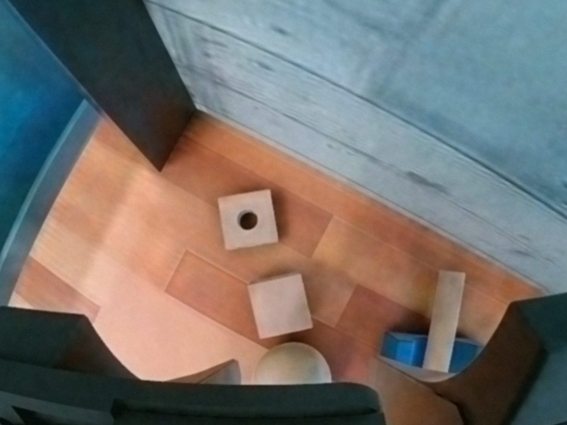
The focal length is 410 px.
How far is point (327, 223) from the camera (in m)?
0.242
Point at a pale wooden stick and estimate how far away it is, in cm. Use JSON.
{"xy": [437, 355], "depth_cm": 20.8}
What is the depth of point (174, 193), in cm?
23.8
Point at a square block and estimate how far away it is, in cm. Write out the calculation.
Position in the image: (230, 205)
Endpoints: (243, 193), (252, 246)
Size in the image = sqrt((252 - 243)**2 + (246 - 193)**2) = 54 px
Actual size ~ 3.0 cm
Distance from the camera = focal length * actual size / size in the image = 410 * 3.0 / 54 = 22.8 cm
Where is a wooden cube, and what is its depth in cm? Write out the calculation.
Position in the image: (281, 303)
Endpoints: (252, 311), (306, 298)
Size in the image = sqrt((306 - 252)**2 + (311 - 298)**2) = 56 px
Actual size ~ 2.8 cm
Distance from the camera = focal length * actual size / size in the image = 410 * 2.8 / 56 = 20.5 cm
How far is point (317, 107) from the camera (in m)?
0.155
